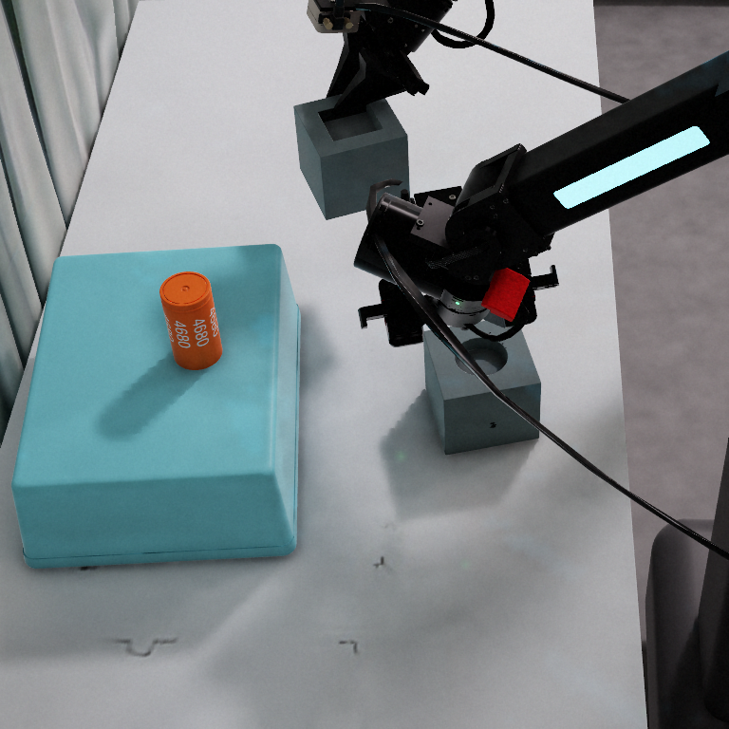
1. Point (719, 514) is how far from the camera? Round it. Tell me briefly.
About 5 ft from the camera.
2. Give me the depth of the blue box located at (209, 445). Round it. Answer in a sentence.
The camera is 4 ft from the blue box located at (209, 445).
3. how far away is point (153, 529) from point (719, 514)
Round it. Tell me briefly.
Roughly 2 ft.
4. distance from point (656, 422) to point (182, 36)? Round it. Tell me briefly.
approx 3 ft
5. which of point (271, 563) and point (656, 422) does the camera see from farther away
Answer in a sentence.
I think point (656, 422).
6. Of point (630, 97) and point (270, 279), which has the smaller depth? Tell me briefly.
Point (270, 279), by the look of it.
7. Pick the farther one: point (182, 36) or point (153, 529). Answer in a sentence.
I think point (182, 36).
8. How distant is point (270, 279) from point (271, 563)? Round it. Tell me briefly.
Approximately 1 ft.
